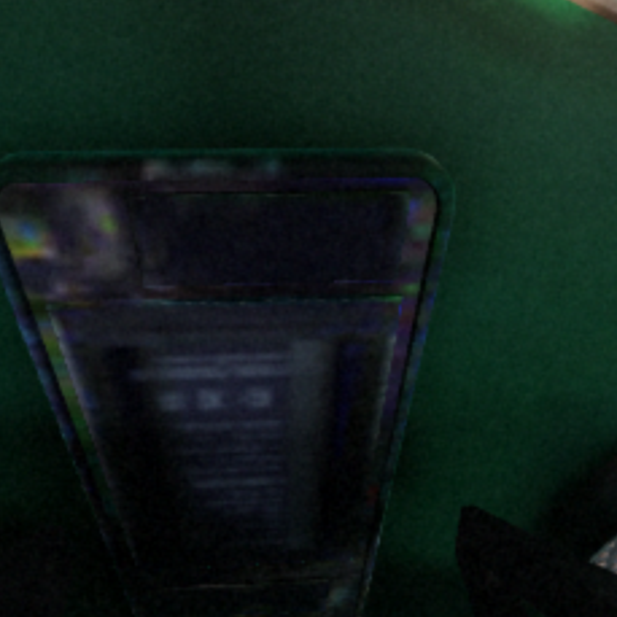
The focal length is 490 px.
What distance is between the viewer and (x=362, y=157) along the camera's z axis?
7.6 centimetres

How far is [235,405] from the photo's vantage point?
97 millimetres

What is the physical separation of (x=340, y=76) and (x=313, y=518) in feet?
0.316

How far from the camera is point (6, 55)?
0.071m

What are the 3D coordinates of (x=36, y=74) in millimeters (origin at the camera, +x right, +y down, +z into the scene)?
(-39, -31, 73)

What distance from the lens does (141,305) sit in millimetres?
83

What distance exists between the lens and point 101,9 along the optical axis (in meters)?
0.070

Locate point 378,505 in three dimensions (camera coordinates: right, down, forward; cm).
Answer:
(1.7, 5.1, 11.9)

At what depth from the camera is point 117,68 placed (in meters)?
0.074

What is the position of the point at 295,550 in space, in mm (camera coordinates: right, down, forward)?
(-4, 68, 126)

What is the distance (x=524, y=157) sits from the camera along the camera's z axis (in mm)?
87

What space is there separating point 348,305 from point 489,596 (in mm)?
67

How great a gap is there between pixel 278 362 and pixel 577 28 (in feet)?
0.221

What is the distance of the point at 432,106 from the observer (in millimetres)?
82

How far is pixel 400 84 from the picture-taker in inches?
3.13
